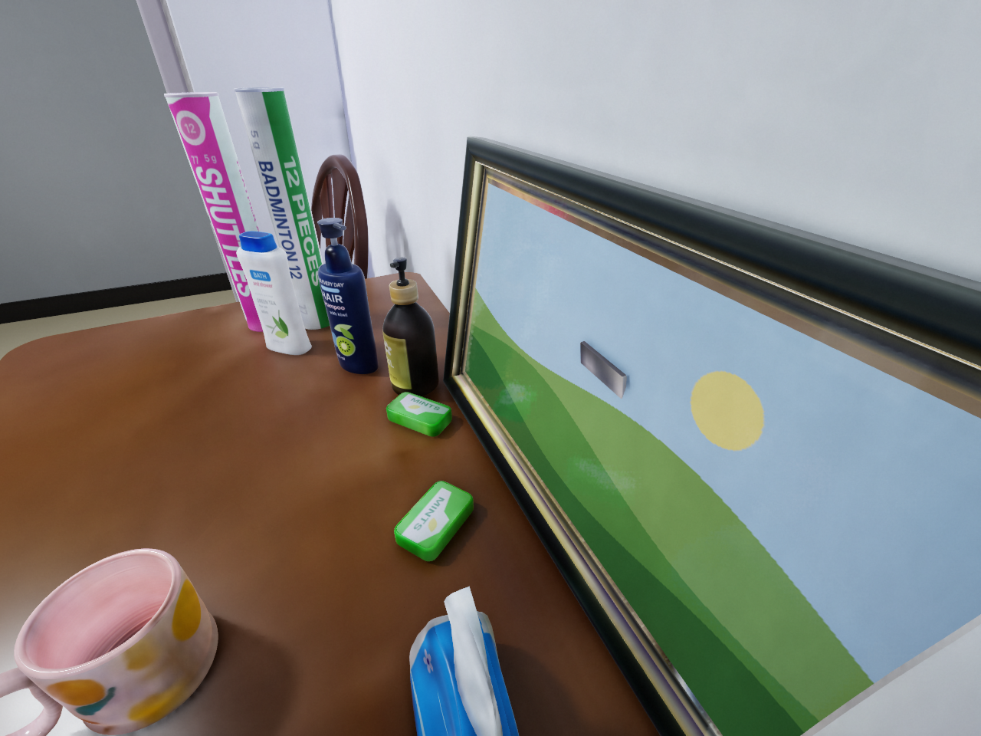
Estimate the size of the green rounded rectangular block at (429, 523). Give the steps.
Physical size: about 8.6 cm
Edges: (409, 551), (458, 487)
Apparent size = sqrt((458 - 409)^2 + (551 - 487)^2) = 81 px
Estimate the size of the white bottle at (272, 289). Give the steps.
Physical size: about 21.1 cm
Edges: (253, 230), (293, 354)
Apparent size = sqrt((293 - 253)^2 + (354 - 230)^2) = 130 px
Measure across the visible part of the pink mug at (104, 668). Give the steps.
Physical size: about 12.4 cm
Edges: (55, 589), (141, 728)
Apparent size = sqrt((141 - 55)^2 + (728 - 589)^2) = 163 px
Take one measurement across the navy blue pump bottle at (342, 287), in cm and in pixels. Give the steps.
Physical size: about 24.5 cm
Edges: (326, 218), (364, 374)
Apparent size = sqrt((364 - 326)^2 + (374 - 218)^2) = 161 px
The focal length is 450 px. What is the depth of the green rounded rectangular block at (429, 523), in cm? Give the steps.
Distance = focal length * physical size / apparent size = 450 * 8.6 / 81 = 47.8 cm
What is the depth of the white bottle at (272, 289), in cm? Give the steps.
Distance = focal length * physical size / apparent size = 450 * 21.1 / 130 = 73.0 cm
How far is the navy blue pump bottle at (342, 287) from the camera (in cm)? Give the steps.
Distance = focal length * physical size / apparent size = 450 * 24.5 / 161 = 68.5 cm
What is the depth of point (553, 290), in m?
0.432
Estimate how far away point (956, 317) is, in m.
0.165
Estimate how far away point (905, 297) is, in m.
0.177
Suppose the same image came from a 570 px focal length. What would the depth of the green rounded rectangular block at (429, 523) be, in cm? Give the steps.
Distance = focal length * physical size / apparent size = 570 * 8.6 / 81 = 60.5 cm
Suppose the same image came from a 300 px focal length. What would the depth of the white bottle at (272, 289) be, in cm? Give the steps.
Distance = focal length * physical size / apparent size = 300 * 21.1 / 130 = 48.7 cm
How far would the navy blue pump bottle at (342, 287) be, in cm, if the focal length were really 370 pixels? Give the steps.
Distance = focal length * physical size / apparent size = 370 * 24.5 / 161 = 56.3 cm
